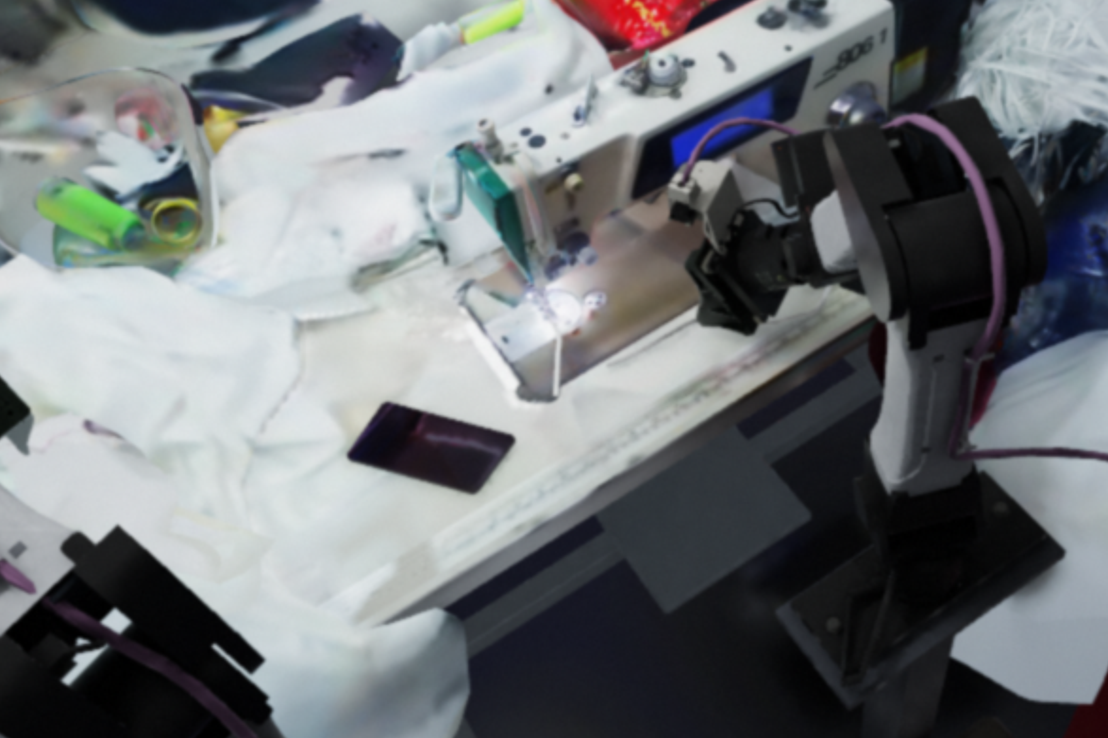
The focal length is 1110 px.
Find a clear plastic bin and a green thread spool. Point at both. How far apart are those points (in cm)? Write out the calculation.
Clear plastic bin: pixel (108, 134), depth ≈ 126.6 cm
Green thread spool: pixel (119, 231), depth ≈ 119.6 cm
Difference across the image ≈ 12.5 cm
Depth difference = 126.6 - 119.6 = 7.0 cm
Distance = sqrt(difference across the image^2 + depth difference^2) = sqrt(12.5^2 + 7.0^2) = 14.3 cm
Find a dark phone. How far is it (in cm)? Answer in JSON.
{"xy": [474, 457], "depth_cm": 105.7}
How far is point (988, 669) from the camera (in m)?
1.180
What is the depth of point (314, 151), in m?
1.237
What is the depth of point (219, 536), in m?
0.988
